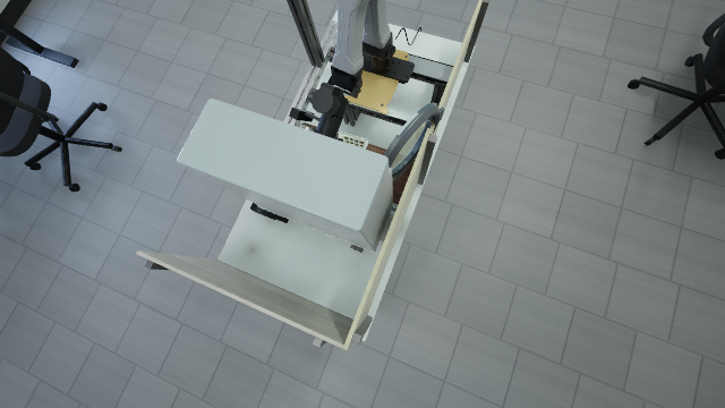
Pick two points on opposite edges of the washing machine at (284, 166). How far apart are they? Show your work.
Physical span ≈ 46.4 cm
Opposite edges: (191, 130), (391, 208)
Apparent span = sqrt((391 - 191)^2 + (208 - 130)^2) = 215 px
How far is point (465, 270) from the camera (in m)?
1.797
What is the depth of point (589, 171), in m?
1.856
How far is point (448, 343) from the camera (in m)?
1.719
